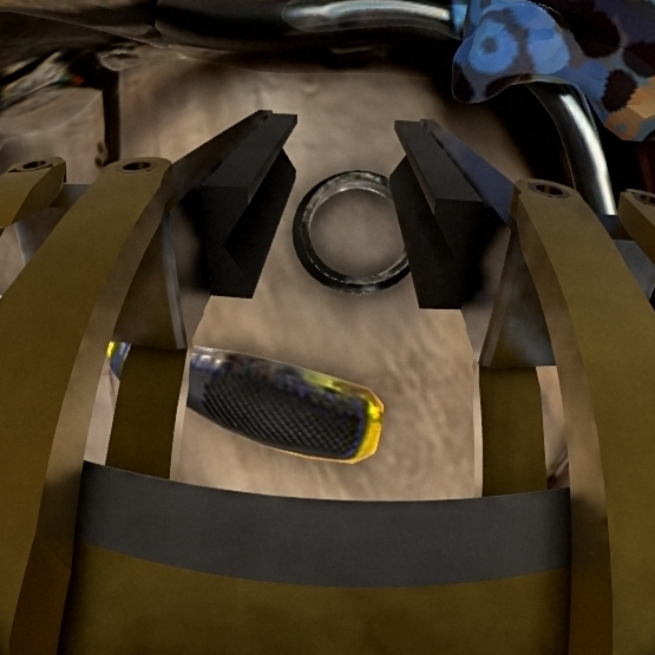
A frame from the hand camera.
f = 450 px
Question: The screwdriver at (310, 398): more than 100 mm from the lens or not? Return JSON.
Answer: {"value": true}

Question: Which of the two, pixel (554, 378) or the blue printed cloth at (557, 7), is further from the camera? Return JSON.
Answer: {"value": "pixel (554, 378)"}

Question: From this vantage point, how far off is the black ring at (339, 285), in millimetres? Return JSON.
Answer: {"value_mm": 192}

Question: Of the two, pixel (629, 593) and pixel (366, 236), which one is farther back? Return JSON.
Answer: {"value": "pixel (366, 236)"}

